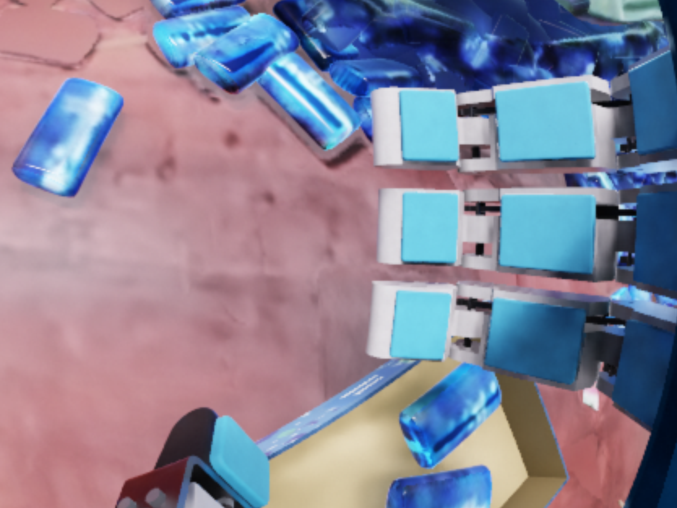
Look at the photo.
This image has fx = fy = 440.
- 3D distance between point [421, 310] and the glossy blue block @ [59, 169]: 16.2 centimetres
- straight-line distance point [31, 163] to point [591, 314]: 22.4 centimetres
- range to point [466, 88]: 30.6 centimetres
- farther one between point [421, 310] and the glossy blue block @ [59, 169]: the glossy blue block @ [59, 169]
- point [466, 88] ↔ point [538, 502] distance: 27.9 centimetres
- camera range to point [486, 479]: 21.0 centimetres
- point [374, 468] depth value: 20.3 centimetres
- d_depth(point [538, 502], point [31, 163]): 5.7 centimetres
